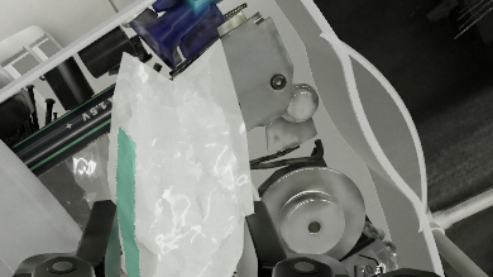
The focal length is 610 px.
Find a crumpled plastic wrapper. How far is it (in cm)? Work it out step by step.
Pixel: (171, 213)
Edges: (117, 210), (253, 205)
Apparent size = sqrt((253 - 117)^2 + (210 - 205)^2) = 136 px
Real size ≈ 3.3 cm
Depth = focal length * real size / apparent size = 610 * 3.3 / 136 = 14.8 cm
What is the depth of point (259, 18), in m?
0.211
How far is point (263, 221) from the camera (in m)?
0.145
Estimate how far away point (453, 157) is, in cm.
124.5
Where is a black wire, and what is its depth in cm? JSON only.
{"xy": [320, 152], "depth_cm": 23.5}
